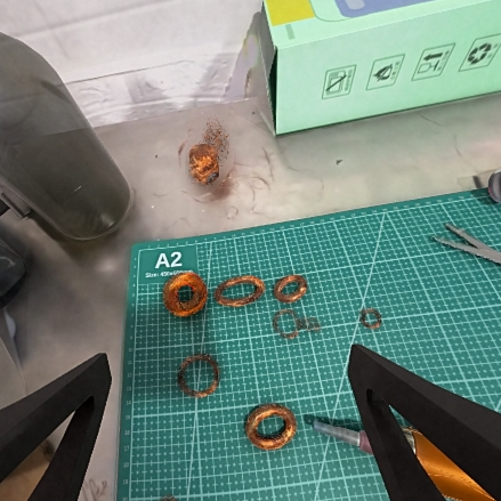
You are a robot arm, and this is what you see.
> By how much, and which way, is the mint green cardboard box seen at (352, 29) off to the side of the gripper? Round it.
12 centimeters to the right or so.
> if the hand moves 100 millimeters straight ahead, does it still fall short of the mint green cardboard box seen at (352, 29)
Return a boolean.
True
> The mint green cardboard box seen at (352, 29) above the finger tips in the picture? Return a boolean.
True.
